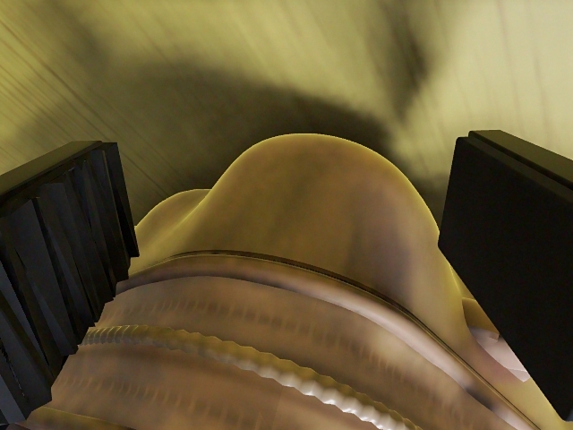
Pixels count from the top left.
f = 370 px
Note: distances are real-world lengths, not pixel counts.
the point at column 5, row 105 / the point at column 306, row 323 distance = 15.0 cm
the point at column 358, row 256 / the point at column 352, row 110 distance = 5.1 cm
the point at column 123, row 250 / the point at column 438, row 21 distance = 8.7 cm
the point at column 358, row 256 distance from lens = 7.4 cm
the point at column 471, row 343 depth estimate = 9.5 cm
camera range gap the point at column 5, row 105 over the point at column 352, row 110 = 3.5 cm
